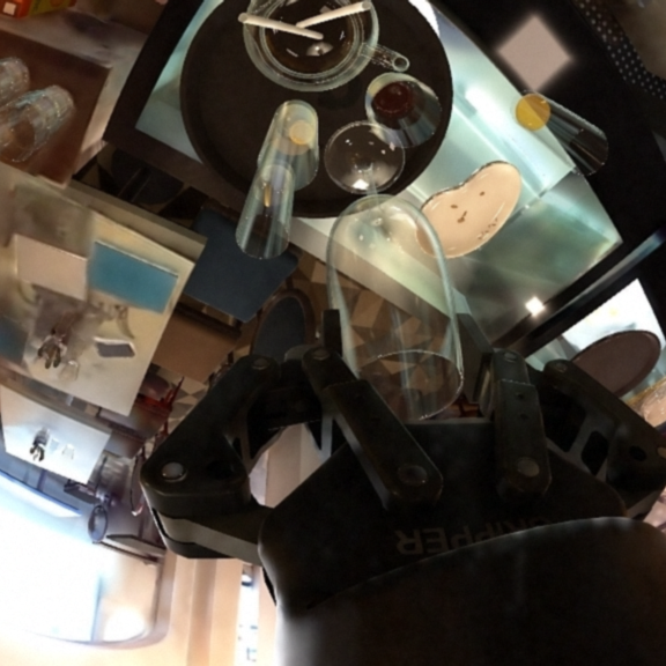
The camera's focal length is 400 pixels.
Query: What lateral and vertical jog brings the TCP onto the line toward the tall glass at [524, 108]? Say it as you would aloud.
Result: Nine inches right, six inches up.
Query: To grab the drinking glass at [414, 100], do I steer left or right?
Result: Right.
Query: How much up or down, in end-effector terms, separates the jaws' aim from the drinking glass at [414, 100]? Say it as you would aloud.
Result: Six inches up.
Query: Tell me how much farther the gripper must advance to line up with the drinking glass at [414, 100]. Say it as you would aloud.
Result: Fifteen inches.
